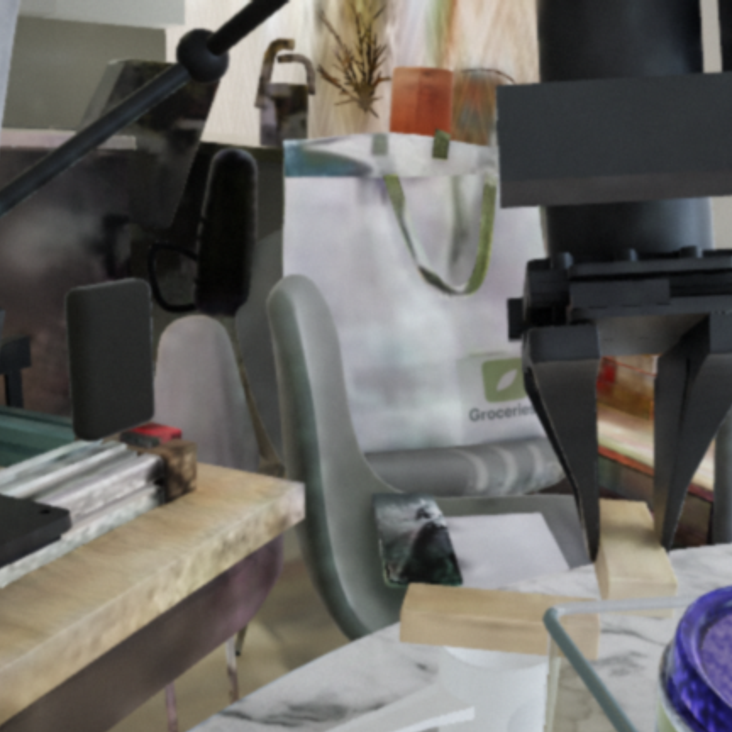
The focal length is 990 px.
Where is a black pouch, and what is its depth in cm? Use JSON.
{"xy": [417, 546], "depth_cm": 121.9}
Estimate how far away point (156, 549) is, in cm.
63.7
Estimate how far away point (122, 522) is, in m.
0.67
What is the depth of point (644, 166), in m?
0.25
